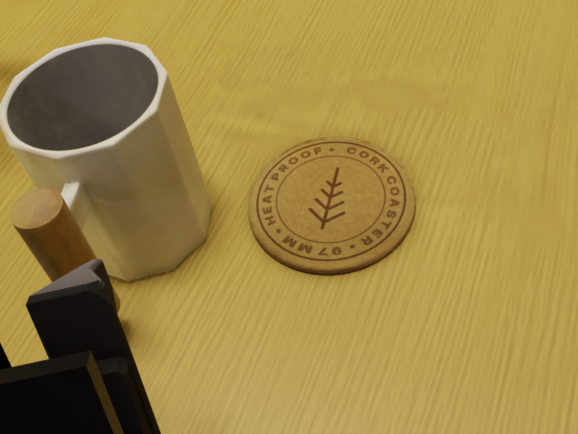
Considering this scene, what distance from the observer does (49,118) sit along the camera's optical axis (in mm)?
361

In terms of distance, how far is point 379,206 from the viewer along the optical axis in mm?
383

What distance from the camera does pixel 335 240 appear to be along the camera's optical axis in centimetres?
37.3

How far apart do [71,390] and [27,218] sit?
14.4 cm

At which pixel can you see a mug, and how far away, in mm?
[125,112], 384 mm

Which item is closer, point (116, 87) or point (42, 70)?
point (42, 70)

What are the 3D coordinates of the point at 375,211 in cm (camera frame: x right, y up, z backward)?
(4.9, 0.3, -38.1)

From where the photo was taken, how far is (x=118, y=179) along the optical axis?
316mm

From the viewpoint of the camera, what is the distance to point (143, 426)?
0.18 metres

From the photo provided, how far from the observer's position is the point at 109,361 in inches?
7.08

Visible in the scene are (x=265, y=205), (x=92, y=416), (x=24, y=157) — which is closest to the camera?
(x=92, y=416)

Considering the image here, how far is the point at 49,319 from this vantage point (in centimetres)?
17.5

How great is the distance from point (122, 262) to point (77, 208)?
6.2 cm

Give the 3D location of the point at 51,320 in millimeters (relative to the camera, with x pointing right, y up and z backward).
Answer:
(-62, -27, -175)

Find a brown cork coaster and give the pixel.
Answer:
[355, 188]

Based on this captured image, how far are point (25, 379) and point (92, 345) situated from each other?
32 mm

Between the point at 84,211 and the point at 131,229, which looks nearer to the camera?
the point at 84,211

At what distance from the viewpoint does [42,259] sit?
0.29 m

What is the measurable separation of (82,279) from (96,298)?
0.67 inches
